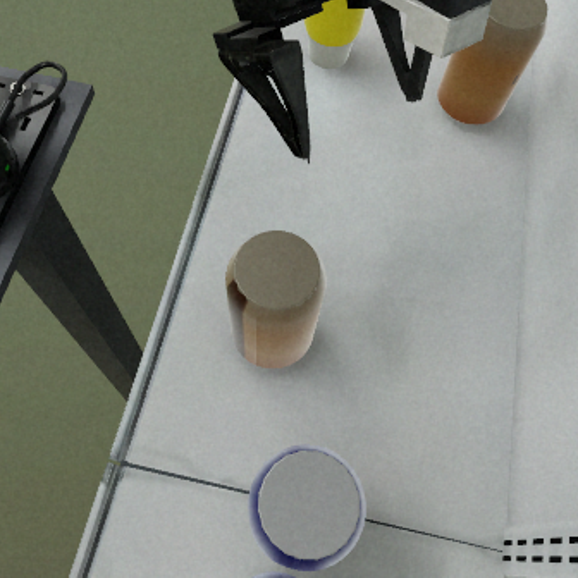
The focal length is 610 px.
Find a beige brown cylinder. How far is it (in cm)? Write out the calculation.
Pixel: (262, 284)
Edge pixels: (227, 299), (323, 299)
Apparent size = 323 − 227 = 96 px
Physical size ≈ 6.0 cm
Depth = focal length × physical size / apparent size = 610 × 6.0 / 96 = 38.1 cm
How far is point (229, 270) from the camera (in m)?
0.386
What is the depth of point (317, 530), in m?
0.317
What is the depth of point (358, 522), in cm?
32.4
